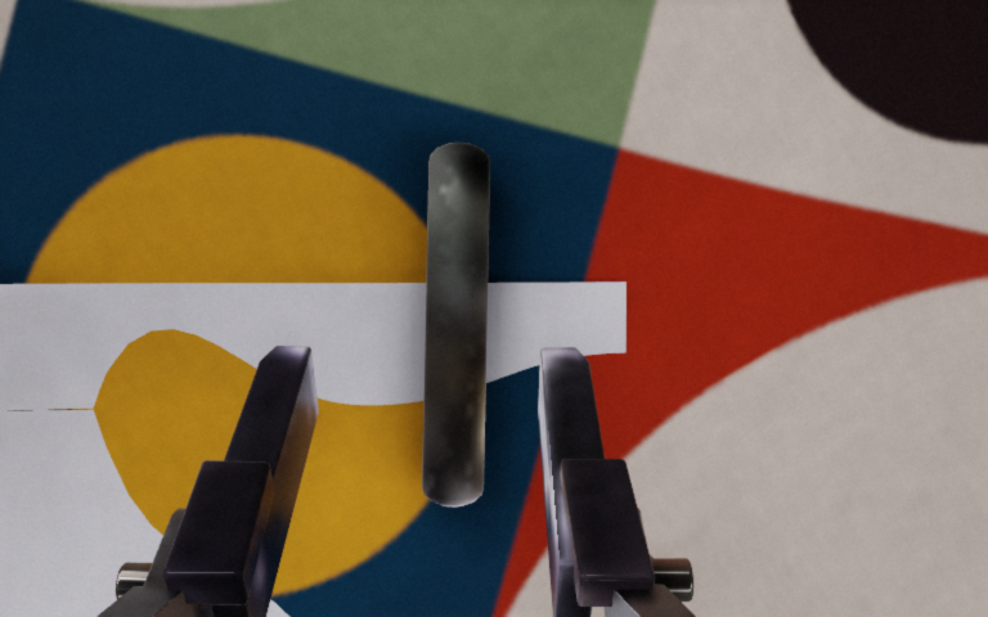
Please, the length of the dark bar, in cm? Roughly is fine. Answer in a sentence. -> A ruler laid along the dark bar would read about 9 cm.
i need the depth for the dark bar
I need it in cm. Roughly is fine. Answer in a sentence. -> The distance between the lens and the dark bar is 22 cm.
